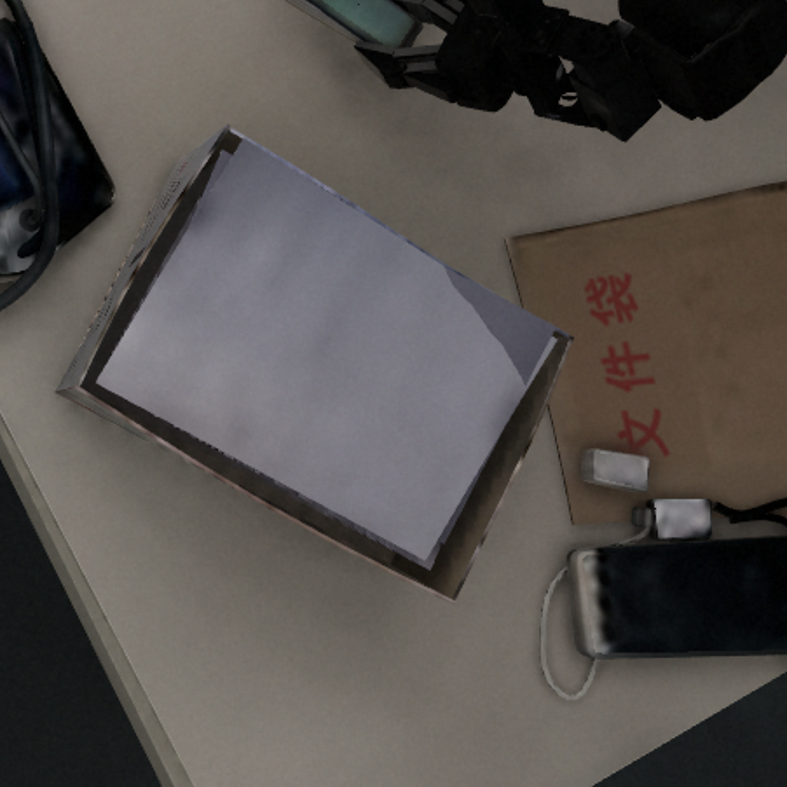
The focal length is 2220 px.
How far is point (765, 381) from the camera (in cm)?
193.6
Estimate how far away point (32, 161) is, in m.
1.85
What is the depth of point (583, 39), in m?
1.68
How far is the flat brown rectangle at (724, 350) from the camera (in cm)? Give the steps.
Physical size ≈ 27.2 cm
Edges: (702, 199), (747, 509)
Size in the image = √((747 − 702)² + (509 − 199)²) = 313 px
Distance = focal length × physical size / size in the image = 2220 × 27.2 / 313 = 192.9 cm
